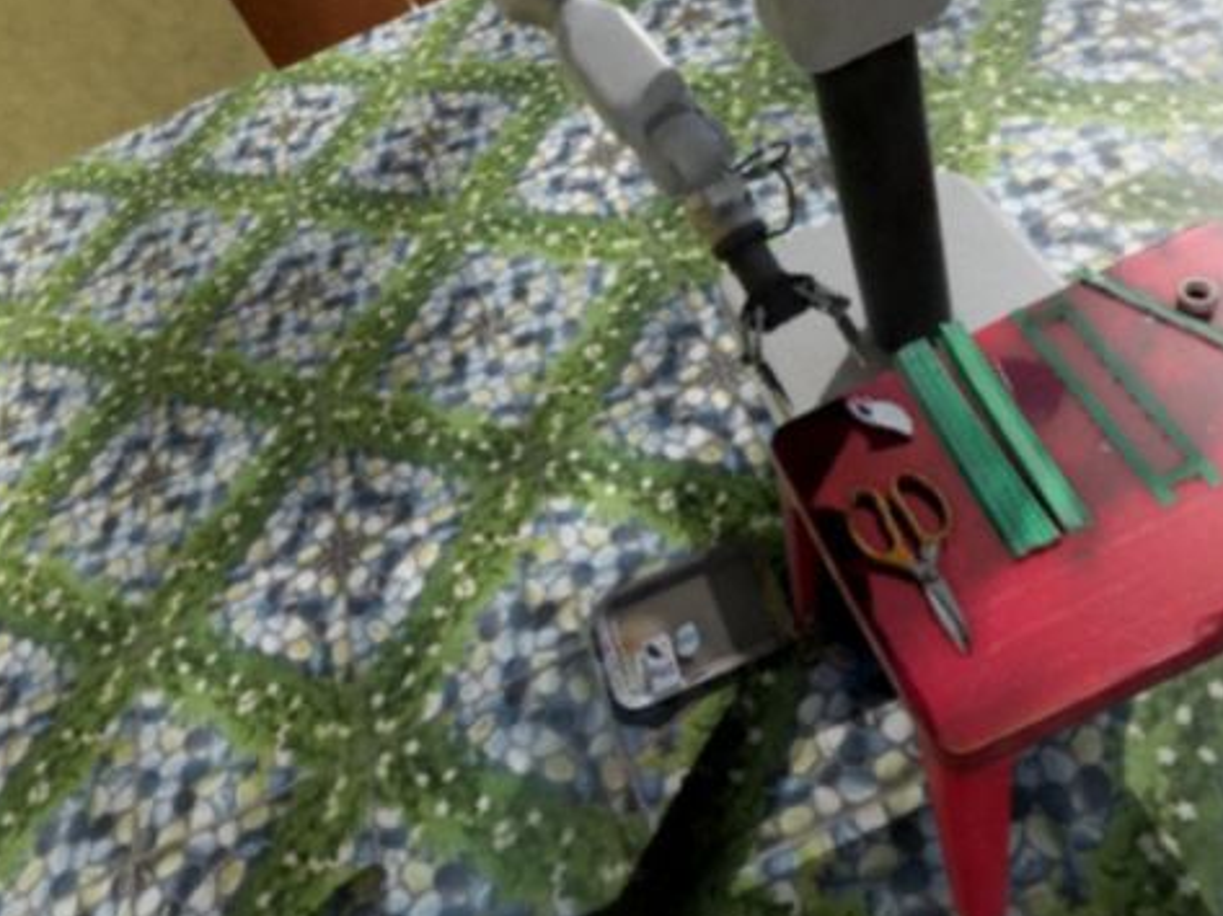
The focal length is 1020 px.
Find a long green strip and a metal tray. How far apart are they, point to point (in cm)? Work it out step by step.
Long green strip: at (1040, 469), depth ≈ 108.6 cm
Metal tray: at (730, 575), depth ≈ 166.5 cm
Offset across the image ≈ 39.5 cm
Depth offset = 166.5 - 108.6 = 57.9 cm
Total distance = sqrt(offset across the image^2 + depth offset^2) = sqrt(39.5^2 + 57.9^2) = 70.1 cm
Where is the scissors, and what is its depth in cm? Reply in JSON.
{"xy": [937, 596], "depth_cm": 102.2}
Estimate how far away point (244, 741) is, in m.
1.71
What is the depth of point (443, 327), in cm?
226.4
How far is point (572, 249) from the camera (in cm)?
231.9
